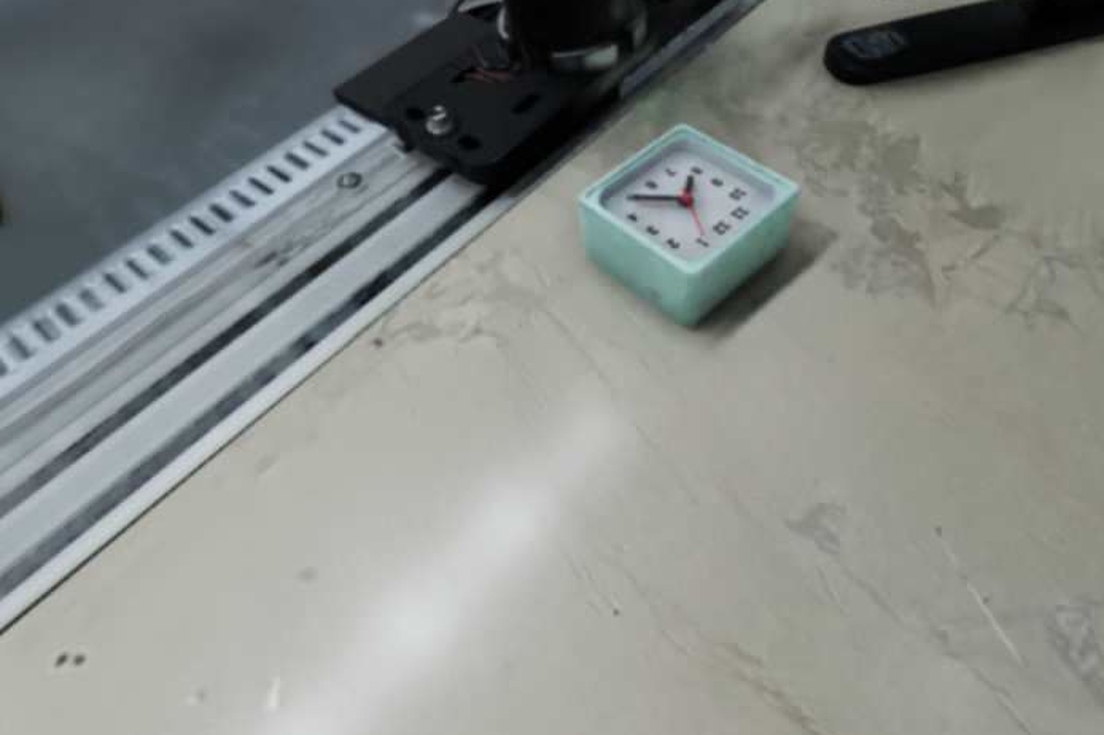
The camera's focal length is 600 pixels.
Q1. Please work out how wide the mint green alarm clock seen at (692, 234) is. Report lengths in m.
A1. About 0.066m across.

